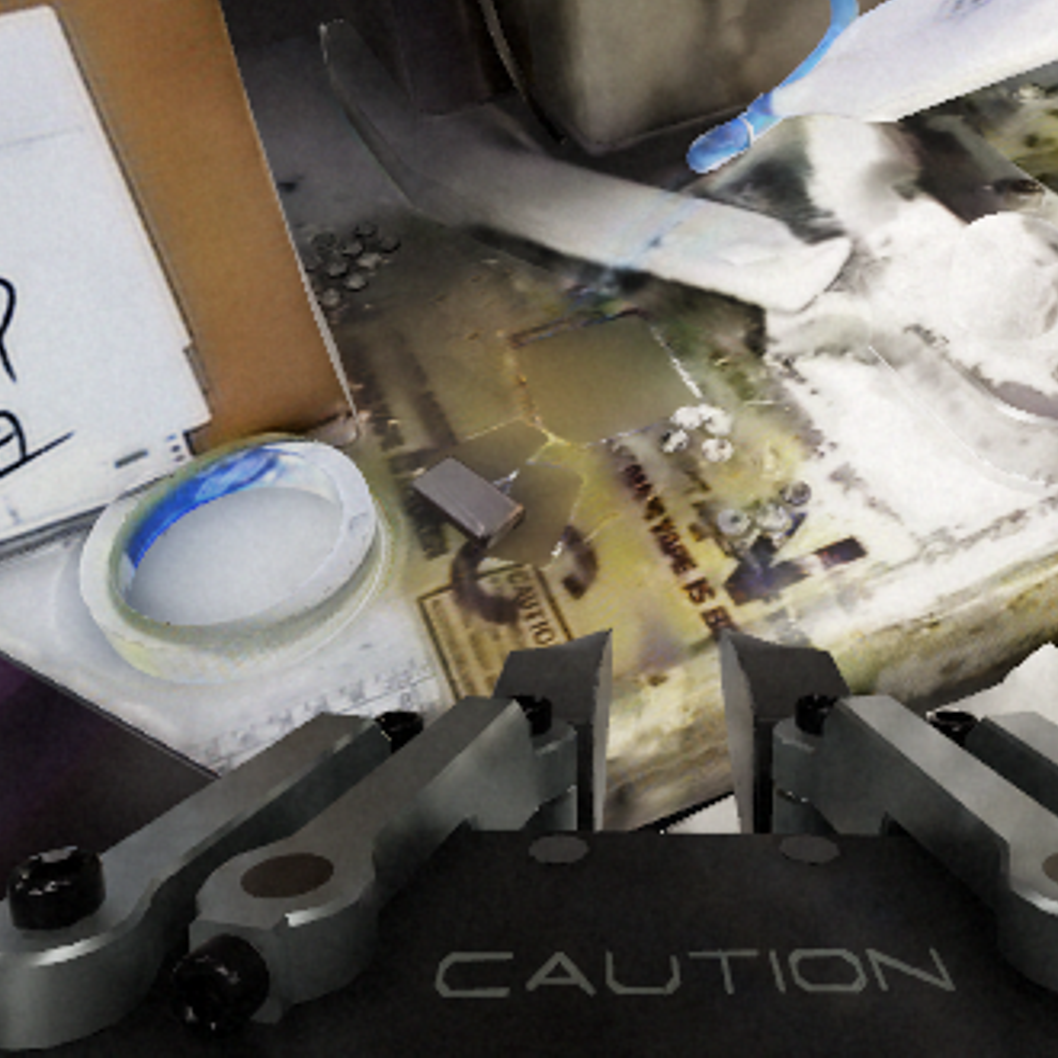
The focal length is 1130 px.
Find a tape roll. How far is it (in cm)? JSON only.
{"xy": [142, 508], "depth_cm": 36.4}
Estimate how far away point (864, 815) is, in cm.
10.0
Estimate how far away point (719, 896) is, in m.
0.08
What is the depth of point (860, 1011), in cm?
6.9
